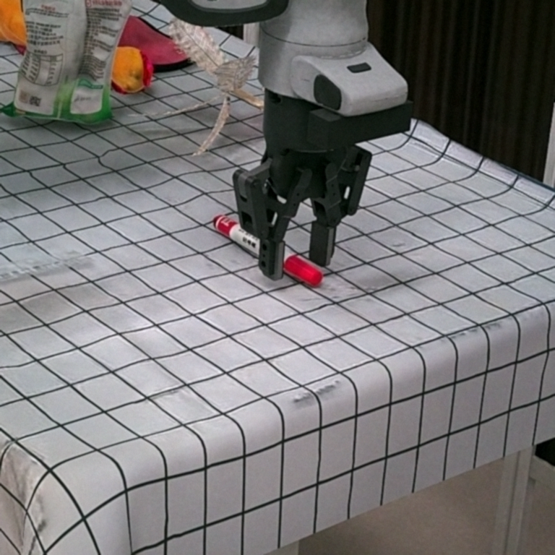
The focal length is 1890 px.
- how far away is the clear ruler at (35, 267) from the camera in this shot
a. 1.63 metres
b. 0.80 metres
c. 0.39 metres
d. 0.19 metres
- a. 1.63 metres
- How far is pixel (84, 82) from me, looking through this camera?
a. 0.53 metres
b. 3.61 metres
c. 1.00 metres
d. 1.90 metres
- d. 1.90 metres
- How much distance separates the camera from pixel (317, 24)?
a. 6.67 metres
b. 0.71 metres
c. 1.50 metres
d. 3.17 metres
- c. 1.50 metres
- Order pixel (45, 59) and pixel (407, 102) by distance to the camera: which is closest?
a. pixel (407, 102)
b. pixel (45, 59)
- a. pixel (407, 102)
